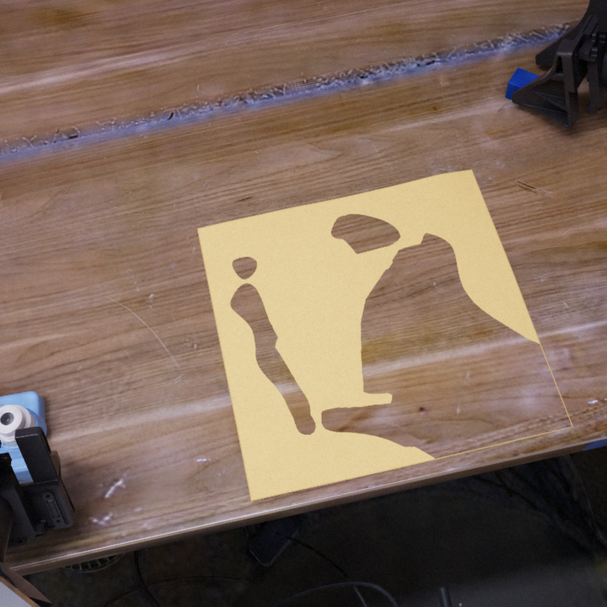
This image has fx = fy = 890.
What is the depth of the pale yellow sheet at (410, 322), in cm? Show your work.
True span ≈ 30.2 cm
Edge pixels: (224, 364), (523, 298)
Apparent span = √((523 - 224)² + (364 - 298)²) = 306 px
Depth = focal length · true span / apparent span = 890 · 30.2 / 306 = 87.8 cm
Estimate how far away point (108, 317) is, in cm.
89.3
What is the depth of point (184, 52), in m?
1.056
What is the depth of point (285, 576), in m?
1.612
